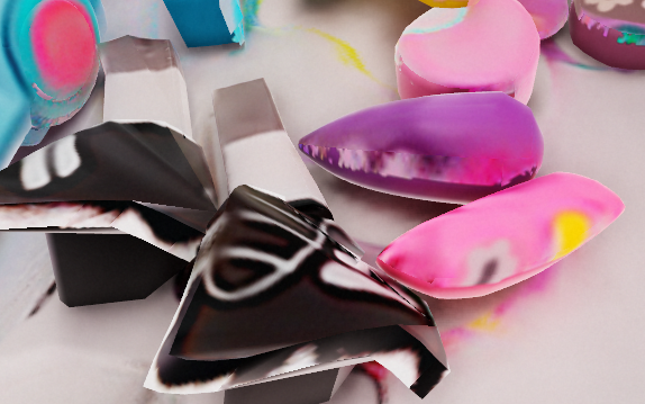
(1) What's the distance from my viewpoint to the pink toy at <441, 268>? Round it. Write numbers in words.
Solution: Five inches
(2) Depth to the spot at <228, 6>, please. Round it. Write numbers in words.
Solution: Seven inches
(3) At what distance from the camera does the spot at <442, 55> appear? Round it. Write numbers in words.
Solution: Six inches
